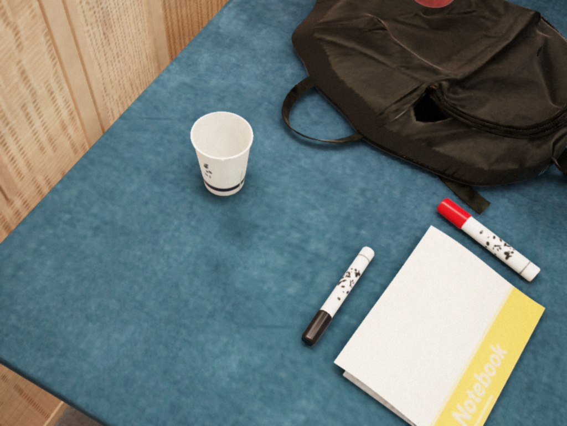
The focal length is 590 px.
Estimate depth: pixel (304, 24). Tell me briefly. I'd estimate 0.909 metres.
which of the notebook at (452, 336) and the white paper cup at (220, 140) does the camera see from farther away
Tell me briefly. It's the white paper cup.
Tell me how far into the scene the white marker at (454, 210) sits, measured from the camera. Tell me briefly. Roughly 0.734 metres from the viewpoint.
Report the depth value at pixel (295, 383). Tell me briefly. Depth: 0.627 metres.
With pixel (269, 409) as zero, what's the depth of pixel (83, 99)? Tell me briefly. Pixel (83, 99) is farther by 0.238 metres.
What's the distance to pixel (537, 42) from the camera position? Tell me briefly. About 0.854 metres from the camera.
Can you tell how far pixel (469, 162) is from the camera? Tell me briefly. It's about 0.759 metres away.
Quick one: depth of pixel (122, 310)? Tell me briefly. It's 0.662 metres away.
